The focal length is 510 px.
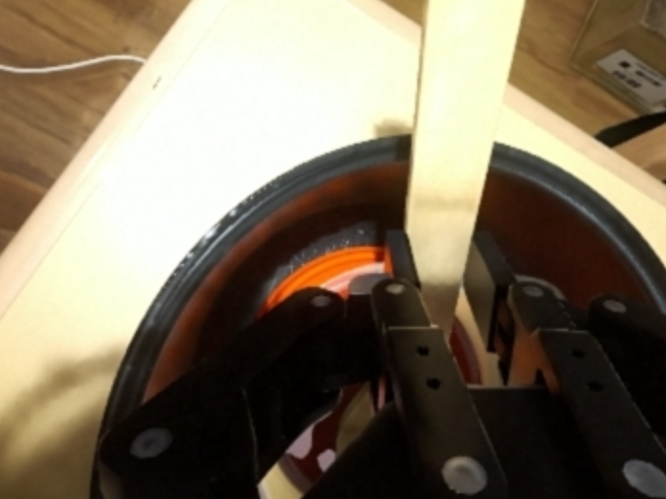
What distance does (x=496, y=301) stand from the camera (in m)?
0.135

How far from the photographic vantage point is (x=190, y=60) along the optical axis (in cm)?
32.3

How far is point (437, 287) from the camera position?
0.580 feet

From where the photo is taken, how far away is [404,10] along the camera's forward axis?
1154mm

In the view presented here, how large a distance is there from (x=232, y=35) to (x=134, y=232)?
141 millimetres

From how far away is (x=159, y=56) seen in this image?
324 mm

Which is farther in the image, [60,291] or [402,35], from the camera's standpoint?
[402,35]

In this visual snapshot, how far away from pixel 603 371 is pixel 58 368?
0.301 m

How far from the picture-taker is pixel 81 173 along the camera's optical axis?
31.5 centimetres

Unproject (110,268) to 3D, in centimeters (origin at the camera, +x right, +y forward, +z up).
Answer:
(-12.9, 31.7, -0.7)

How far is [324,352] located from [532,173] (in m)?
0.130

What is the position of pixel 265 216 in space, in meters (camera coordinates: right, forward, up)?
(-0.024, 0.188, 0.014)

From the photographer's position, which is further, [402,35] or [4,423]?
[402,35]

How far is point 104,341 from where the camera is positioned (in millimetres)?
316

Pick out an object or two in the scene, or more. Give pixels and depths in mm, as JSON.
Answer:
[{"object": "brown carton", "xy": [661, 12], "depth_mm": 1065}]

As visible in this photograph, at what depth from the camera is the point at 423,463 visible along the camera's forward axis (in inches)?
2.96

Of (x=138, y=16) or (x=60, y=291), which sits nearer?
(x=60, y=291)

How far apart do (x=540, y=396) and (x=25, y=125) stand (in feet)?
3.839
